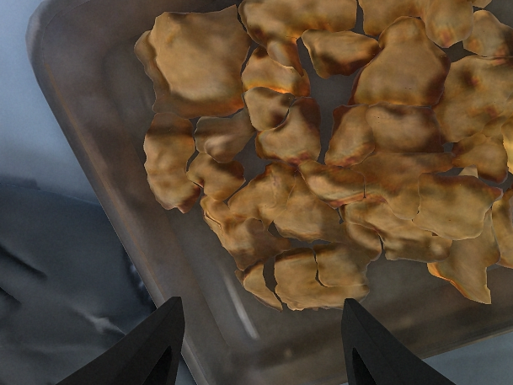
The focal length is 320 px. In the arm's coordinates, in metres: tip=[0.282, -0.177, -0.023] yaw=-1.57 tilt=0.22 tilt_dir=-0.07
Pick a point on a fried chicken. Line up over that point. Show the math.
Fried chicken: pixel (190, 51)
Spot straight below the gripper: (263, 235)
Error right in the image ~ -0.035 m
Error up in the image ~ 0.093 m
Image right, in the arm's axes = (cos(yaw), sin(yaw)) = (cos(-1.57), sin(-1.57)) = (0.001, -1.000)
Image up, in the arm's axes = (-sin(yaw), cos(yaw)) = (1.000, 0.001)
Move = error right * image right + error up * image up = -0.035 * (0.001, -1.000) + 0.093 * (1.000, 0.001) = (0.093, 0.035) m
Goal = tip + move = (0.282, -0.177) + (0.093, 0.035) = (0.375, -0.142) m
Distance to move = sqrt(0.093**2 + 0.035**2) = 0.099 m
Lined up before moving (within 0.02 m)? 0.099 >= 0.02, so no
